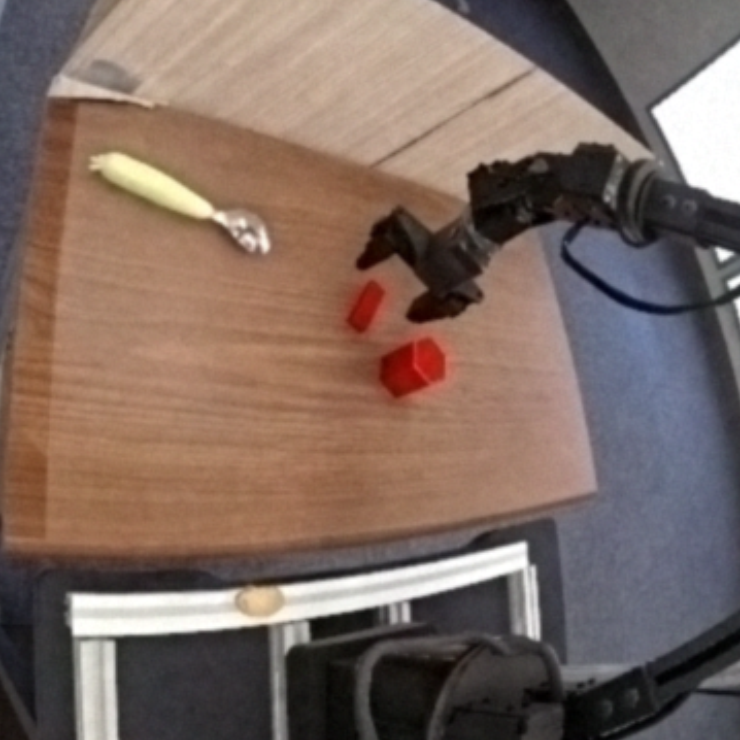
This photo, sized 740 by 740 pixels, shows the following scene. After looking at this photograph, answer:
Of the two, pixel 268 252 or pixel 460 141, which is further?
pixel 460 141

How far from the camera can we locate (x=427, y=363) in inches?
17.84

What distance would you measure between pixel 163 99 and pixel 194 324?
193 millimetres

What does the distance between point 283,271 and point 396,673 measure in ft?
0.972

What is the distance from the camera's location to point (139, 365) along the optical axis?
0.343 meters

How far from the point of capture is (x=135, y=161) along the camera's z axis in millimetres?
366

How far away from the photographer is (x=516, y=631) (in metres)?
0.515

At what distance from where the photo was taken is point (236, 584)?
0.364m

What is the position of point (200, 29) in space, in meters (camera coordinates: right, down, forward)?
(-0.110, -0.239, 0.349)

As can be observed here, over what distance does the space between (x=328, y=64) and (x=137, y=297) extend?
0.768ft

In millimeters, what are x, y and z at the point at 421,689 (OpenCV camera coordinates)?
(38, 173, 290)

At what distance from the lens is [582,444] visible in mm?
650

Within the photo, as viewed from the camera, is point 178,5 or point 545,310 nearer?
point 178,5

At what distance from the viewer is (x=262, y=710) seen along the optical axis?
0.350m

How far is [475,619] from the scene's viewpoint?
49.4 centimetres

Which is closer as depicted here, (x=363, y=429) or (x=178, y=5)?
(x=178, y=5)

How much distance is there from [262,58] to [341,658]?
0.424 metres
